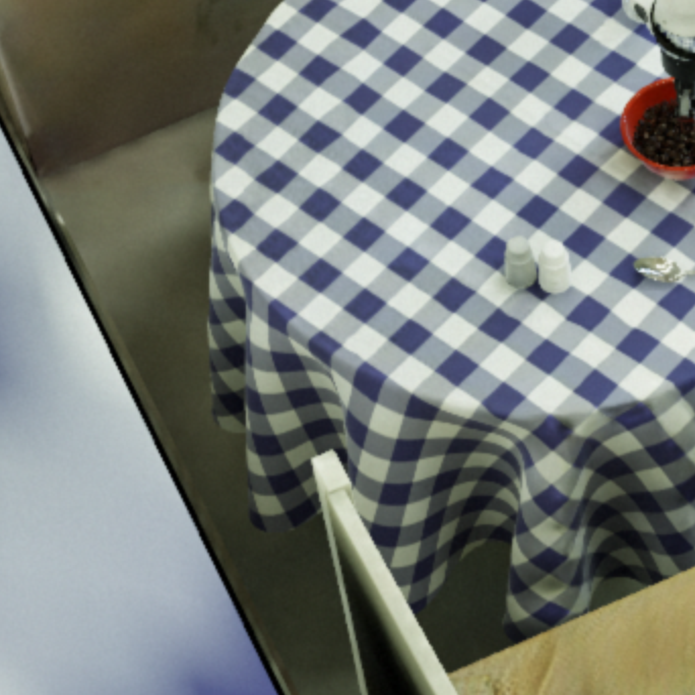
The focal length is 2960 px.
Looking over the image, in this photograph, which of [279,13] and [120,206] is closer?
[279,13]

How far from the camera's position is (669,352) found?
3836 millimetres

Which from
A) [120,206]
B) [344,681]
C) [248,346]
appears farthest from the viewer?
[120,206]

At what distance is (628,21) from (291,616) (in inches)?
41.78

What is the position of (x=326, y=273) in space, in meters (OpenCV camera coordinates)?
(-0.029, -0.100, 3.970)

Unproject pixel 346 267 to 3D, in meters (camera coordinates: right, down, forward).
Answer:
(-0.001, -0.108, 3.973)

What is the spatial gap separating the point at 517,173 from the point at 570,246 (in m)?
0.147

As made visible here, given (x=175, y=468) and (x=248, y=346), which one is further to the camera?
(x=175, y=468)

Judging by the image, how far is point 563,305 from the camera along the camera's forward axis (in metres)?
3.897

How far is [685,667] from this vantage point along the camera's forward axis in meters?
3.482

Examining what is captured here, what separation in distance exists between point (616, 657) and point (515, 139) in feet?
2.853

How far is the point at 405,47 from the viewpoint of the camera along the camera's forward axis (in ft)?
13.733

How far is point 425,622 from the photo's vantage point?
4502 millimetres

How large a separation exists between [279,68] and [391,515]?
26.15 inches

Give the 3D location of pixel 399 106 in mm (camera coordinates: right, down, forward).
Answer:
(72, -336, 4124)

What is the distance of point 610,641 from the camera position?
3.514 meters

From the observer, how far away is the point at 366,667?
3.370 meters

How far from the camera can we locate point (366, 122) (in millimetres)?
4114

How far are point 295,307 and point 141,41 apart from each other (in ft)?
3.734

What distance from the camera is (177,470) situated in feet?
15.040

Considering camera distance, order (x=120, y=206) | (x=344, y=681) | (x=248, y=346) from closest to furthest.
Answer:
(x=248, y=346)
(x=344, y=681)
(x=120, y=206)

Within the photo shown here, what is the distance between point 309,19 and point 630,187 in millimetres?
559
